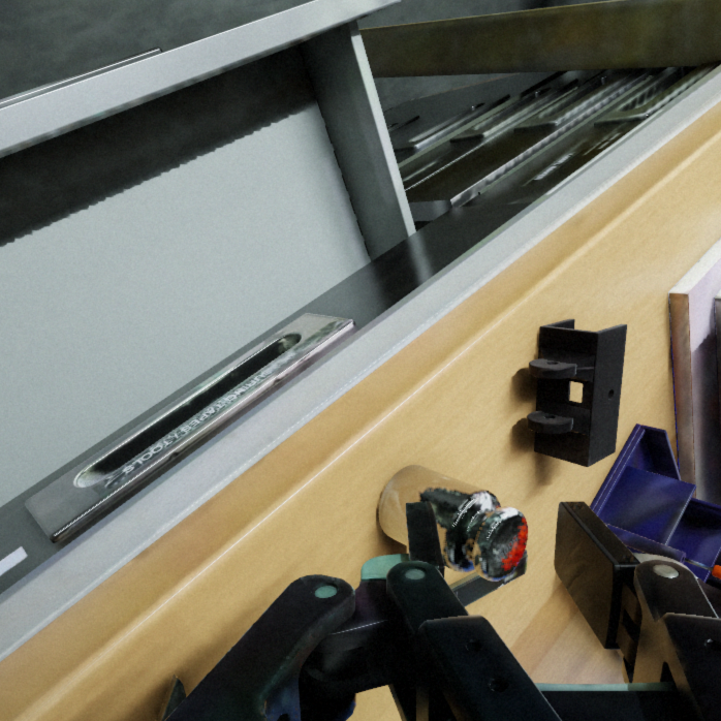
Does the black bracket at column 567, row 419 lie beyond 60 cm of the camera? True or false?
False.
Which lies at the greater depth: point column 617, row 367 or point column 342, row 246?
Point column 342, row 246.
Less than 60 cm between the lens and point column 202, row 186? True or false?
True.
